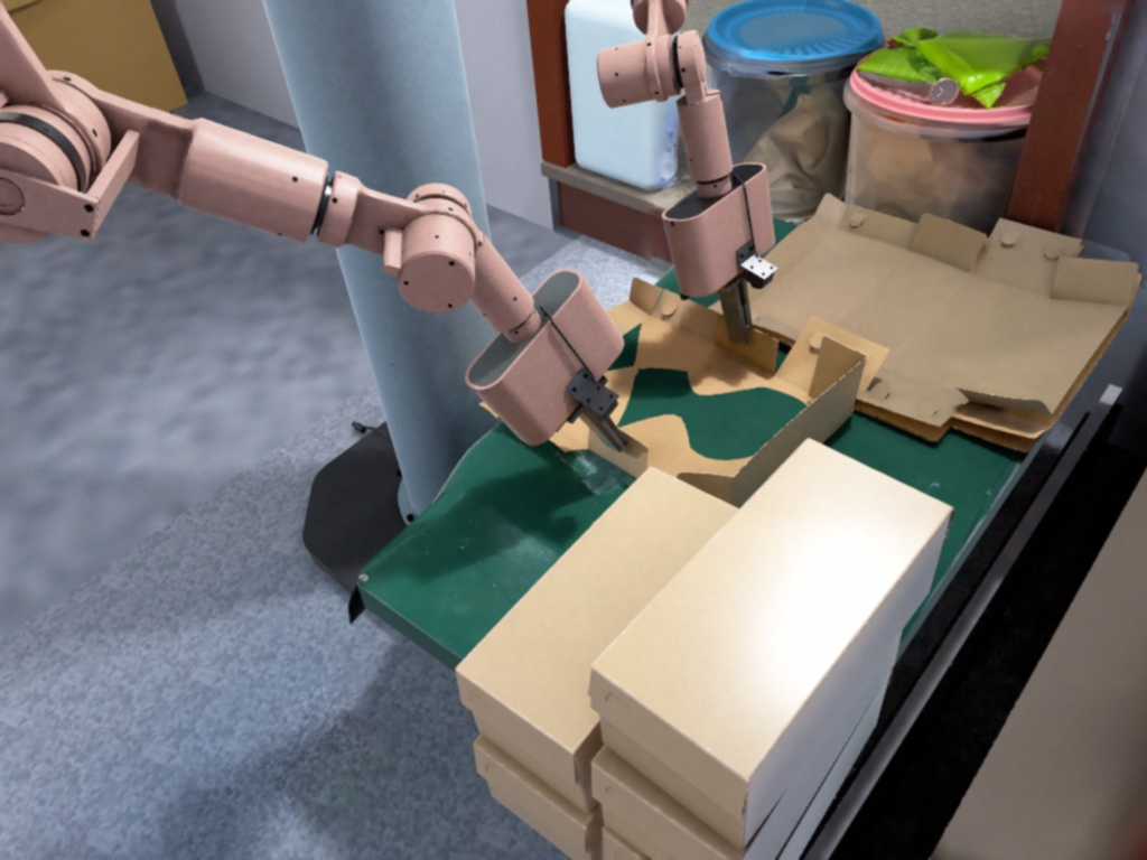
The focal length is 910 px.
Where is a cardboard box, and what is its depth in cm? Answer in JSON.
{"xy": [663, 685], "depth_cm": 51.9}
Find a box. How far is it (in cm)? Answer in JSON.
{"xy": [576, 826], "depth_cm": 65.2}
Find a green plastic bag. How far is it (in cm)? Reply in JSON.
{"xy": [916, 63], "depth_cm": 129.8}
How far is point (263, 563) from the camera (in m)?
1.32
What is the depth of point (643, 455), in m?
0.97
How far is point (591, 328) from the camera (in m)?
0.88
